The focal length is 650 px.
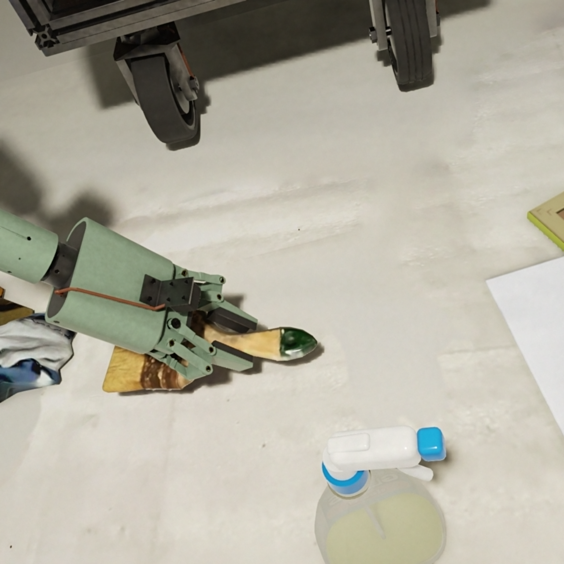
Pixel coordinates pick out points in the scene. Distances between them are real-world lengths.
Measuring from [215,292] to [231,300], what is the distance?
0.489ft

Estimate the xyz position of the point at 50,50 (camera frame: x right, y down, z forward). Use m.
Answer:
(-0.275, -0.275, 0.768)

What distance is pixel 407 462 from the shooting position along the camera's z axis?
413mm

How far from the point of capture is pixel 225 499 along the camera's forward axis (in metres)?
0.648

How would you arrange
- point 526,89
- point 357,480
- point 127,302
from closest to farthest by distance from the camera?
point 357,480 → point 127,302 → point 526,89

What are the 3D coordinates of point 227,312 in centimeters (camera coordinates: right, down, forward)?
(-5.6, 3.1, 65.6)

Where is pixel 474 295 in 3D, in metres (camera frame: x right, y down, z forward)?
(0.212, 0.015, 0.713)

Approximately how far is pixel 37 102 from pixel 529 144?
0.850 m

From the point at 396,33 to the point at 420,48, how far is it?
3.8 centimetres

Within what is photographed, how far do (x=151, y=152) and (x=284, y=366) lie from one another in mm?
459

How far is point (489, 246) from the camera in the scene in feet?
2.448

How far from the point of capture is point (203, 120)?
1019 mm

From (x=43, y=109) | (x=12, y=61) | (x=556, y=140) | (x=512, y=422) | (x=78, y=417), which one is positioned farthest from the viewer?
(x=12, y=61)

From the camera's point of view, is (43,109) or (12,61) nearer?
(43,109)

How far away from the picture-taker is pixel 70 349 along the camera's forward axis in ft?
2.629

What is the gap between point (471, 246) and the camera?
0.752 meters

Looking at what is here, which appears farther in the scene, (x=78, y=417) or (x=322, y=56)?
(x=322, y=56)

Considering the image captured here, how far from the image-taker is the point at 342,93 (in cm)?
97.3

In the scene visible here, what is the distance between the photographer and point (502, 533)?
0.567 m

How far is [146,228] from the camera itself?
908 mm

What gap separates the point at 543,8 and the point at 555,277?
19.71 inches

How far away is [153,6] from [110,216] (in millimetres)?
315

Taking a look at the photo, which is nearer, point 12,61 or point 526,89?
point 526,89
